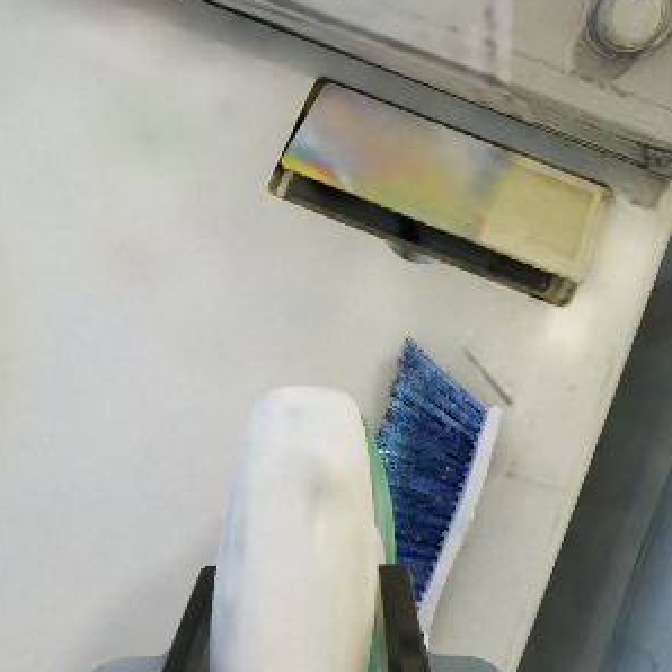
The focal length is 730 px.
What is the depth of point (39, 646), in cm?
46.1
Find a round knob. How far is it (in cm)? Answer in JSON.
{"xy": [646, 19], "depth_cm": 41.9}
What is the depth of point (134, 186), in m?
0.53
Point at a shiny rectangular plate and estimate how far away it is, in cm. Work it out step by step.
Location: (474, 183)
Edge pixels: (302, 123), (597, 238)
Size in pixels = sqrt((597 - 302)^2 + (238 - 123)^2) = 317 px
Actual size ≈ 21.6 cm
Depth = focal length * actual size / size in pixels = 730 * 21.6 / 317 = 49.7 cm
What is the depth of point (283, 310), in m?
0.51
